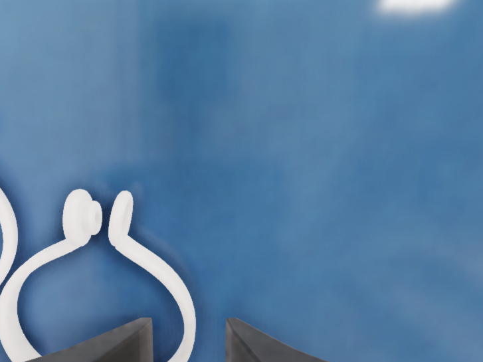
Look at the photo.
Operator: Are your fingers closer to the surface at (482, 39) or the surface at (140, 219)?
Robot: the surface at (140, 219)
Operator: Do the fingers need to come up or go down in the wrist cam's view to aim at the surface at (245, 19)?
Robot: up
